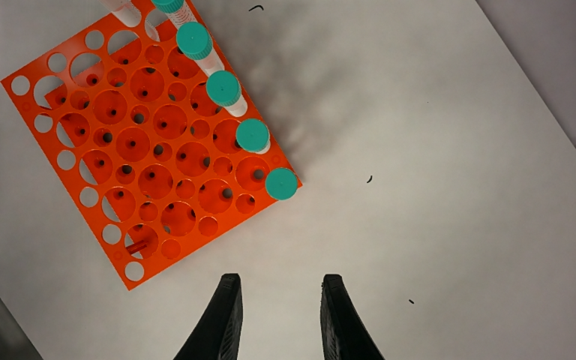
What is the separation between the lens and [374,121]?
32.2cm

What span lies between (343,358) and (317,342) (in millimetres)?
268

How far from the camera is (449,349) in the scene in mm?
324

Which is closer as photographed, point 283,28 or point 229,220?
point 229,220

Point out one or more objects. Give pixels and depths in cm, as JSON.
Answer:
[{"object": "orange test tube rack", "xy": [220, 219], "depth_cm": 26.6}]

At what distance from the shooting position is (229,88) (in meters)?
0.203

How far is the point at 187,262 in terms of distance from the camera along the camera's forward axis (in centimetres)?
32.5

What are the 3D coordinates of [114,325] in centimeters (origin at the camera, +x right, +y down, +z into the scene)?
(-17.7, 14.9, 32.6)

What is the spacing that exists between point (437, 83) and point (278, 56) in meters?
0.163

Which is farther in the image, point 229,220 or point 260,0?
point 260,0

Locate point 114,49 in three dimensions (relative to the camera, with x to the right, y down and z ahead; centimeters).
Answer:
(-17.6, -13.2, 32.3)

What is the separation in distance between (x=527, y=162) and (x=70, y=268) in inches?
18.75

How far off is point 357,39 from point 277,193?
206 mm

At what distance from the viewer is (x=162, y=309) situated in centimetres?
32.5

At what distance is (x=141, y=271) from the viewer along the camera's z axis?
0.325 m

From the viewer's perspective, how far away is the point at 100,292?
0.325 meters

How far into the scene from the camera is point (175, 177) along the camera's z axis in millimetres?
266
